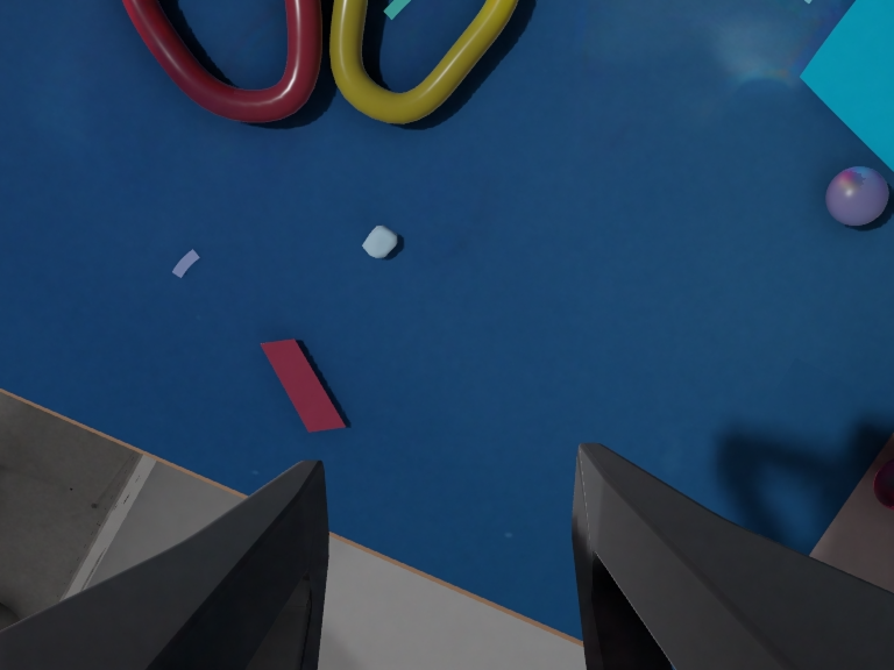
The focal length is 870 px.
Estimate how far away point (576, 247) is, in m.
0.245
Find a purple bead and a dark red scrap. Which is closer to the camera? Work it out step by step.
Purple bead: at (860, 195), depth ≈ 22.8 cm
Dark red scrap: at (326, 417), depth ≈ 25.5 cm
Compare the depths: 22.8 < 25.5
Answer: purple bead
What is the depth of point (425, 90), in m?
0.224
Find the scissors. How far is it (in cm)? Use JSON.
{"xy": [238, 101], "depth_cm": 22.4}
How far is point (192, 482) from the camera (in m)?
1.071
